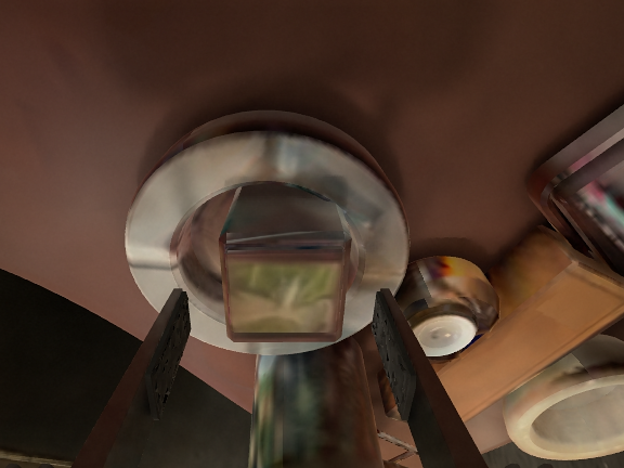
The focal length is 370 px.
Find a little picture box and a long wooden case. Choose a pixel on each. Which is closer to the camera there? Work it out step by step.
Little picture box: at (261, 241), depth ≈ 16.1 cm
Long wooden case: at (561, 309), depth ≈ 22.1 cm
Comparison: 16.1 < 22.1
Closer: little picture box
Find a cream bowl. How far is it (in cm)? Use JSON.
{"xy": [607, 378], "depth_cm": 23.6}
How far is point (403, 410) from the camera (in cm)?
13.3
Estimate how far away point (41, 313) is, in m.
0.523
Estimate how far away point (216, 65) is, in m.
0.183
